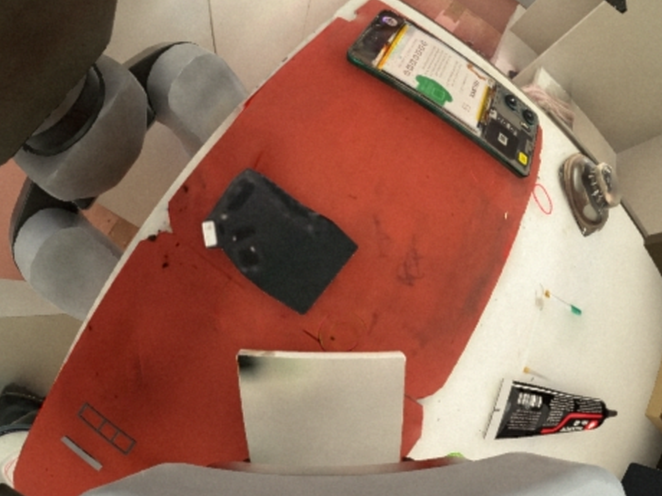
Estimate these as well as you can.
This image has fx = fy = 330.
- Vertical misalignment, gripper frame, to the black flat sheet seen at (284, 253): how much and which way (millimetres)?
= up: 83
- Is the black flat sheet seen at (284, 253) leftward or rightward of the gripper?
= left
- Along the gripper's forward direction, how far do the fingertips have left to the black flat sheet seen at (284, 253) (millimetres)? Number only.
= 64
